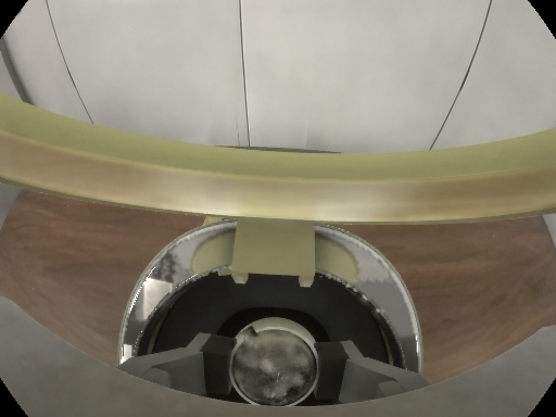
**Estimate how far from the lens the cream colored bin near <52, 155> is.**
11 mm

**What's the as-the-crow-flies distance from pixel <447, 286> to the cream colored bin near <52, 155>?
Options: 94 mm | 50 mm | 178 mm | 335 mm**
335 mm

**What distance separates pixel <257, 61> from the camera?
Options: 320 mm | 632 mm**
320 mm

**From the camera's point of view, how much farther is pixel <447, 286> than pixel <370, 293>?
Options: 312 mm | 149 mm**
149 mm

